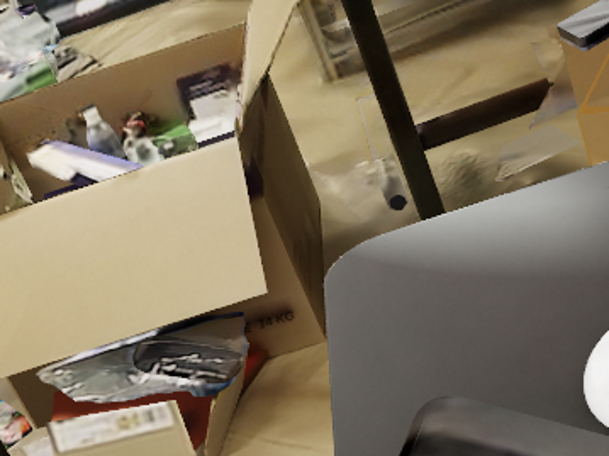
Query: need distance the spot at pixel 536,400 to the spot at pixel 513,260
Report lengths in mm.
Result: 177
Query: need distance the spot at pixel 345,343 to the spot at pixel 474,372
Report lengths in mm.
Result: 123
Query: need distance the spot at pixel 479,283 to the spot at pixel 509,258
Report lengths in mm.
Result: 35
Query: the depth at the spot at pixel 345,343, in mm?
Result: 1036
